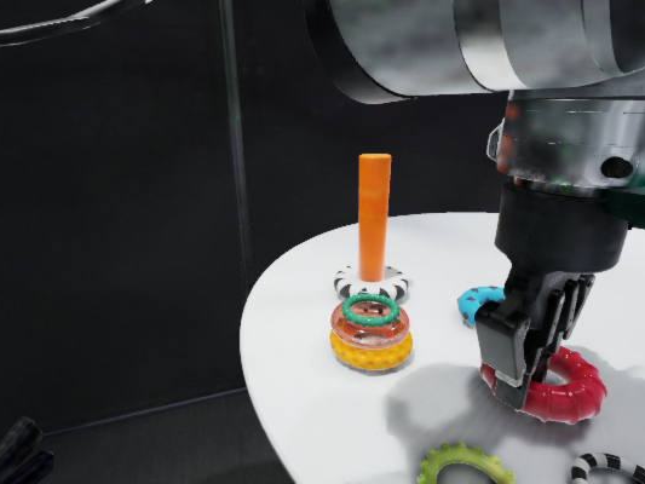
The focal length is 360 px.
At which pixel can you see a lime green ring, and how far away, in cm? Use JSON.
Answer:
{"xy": [506, 474], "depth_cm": 24.1}

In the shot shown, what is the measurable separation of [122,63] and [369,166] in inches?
47.91

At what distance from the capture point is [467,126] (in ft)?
5.781

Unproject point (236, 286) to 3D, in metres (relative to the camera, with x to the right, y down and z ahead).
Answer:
(-0.392, 0.201, 1.637)

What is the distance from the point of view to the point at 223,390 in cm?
178.8

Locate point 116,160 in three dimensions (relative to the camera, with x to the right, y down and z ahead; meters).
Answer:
(-0.761, -0.302, 1.330)

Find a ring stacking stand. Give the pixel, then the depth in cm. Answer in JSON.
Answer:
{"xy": [373, 276], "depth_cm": 48.9}

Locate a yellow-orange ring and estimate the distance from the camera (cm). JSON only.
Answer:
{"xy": [344, 349], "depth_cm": 35.9}

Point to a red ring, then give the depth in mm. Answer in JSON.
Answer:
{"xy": [542, 402], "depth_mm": 278}

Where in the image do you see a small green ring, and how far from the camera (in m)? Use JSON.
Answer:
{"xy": [345, 309], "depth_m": 0.368}

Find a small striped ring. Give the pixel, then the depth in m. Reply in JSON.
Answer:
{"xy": [582, 466], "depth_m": 0.248}

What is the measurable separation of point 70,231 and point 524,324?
1.562 metres

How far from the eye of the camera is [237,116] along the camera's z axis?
145.6cm

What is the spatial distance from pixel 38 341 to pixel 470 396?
1.715m

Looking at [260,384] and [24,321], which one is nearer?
[260,384]

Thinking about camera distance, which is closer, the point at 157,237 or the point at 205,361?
the point at 157,237

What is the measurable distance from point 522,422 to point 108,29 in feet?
5.015

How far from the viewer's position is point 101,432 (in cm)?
159.4

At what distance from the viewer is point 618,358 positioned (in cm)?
37.0

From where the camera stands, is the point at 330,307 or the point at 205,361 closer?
the point at 330,307

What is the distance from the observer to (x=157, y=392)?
5.510 feet

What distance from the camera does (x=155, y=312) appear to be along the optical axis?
1557 mm

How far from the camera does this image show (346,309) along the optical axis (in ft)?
1.206
